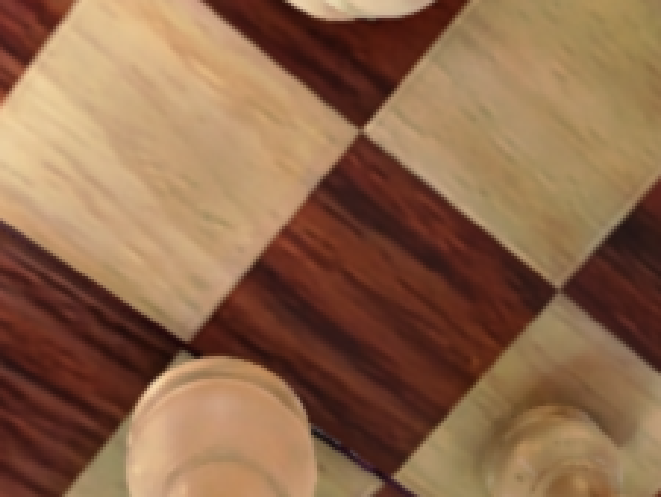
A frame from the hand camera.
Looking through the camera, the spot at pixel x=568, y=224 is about 0.115 m away.
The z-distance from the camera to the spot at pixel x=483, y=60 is 0.107 m.
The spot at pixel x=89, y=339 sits 0.109 m from the camera.
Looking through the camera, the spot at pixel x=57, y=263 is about 0.106 m away.
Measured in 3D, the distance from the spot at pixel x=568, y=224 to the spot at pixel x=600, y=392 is 0.022 m.
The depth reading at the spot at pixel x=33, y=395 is 0.110 m.
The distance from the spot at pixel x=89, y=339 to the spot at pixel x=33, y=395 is 0.009 m.
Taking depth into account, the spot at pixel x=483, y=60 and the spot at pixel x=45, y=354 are 0.056 m apart.
